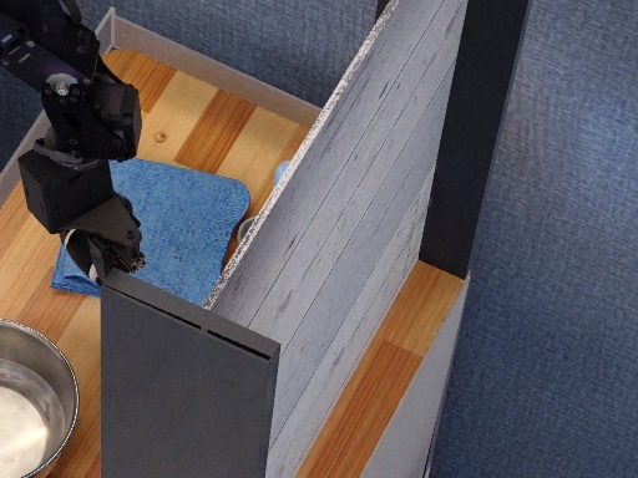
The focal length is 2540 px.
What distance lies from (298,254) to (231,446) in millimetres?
120

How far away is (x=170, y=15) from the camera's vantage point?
1.800m

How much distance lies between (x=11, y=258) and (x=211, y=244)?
0.129m

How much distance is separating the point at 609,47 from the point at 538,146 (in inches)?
5.22

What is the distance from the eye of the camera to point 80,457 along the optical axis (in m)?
1.566

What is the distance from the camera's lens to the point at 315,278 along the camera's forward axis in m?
1.351

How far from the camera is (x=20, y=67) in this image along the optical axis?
142.1cm

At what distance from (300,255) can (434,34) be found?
0.163 metres

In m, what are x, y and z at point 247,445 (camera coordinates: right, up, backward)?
(-0.034, -0.097, -1.198)

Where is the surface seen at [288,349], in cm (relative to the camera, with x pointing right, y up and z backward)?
(-1.6, -5.9, -136.4)

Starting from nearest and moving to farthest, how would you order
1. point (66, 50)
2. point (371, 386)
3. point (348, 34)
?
point (66, 50)
point (371, 386)
point (348, 34)

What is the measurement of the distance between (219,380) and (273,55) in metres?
0.650

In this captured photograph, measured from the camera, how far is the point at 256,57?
1792 mm

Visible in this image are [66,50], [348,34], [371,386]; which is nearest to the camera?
[66,50]

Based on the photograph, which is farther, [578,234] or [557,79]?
[578,234]

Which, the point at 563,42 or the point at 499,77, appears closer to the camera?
the point at 499,77

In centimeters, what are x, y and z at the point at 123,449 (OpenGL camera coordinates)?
(-9.7, -10.5, -126.3)

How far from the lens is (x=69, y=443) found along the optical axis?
5.152 ft

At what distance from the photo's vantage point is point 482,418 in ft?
6.684

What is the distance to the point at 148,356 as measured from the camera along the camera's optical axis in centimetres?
117.3

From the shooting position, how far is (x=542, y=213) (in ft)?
5.843
